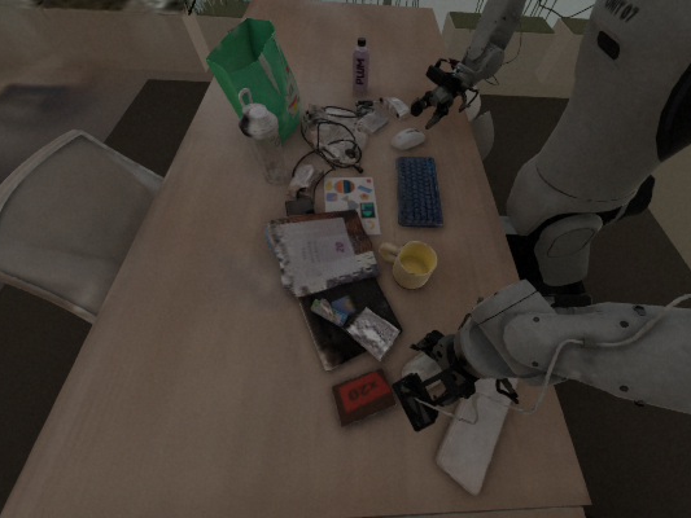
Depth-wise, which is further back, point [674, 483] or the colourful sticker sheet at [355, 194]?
point [674, 483]
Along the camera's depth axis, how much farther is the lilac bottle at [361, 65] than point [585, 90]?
approximately 19 in
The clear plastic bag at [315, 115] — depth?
approximately 36 in
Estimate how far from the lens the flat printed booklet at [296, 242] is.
approximately 26 in
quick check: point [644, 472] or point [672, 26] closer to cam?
point [672, 26]
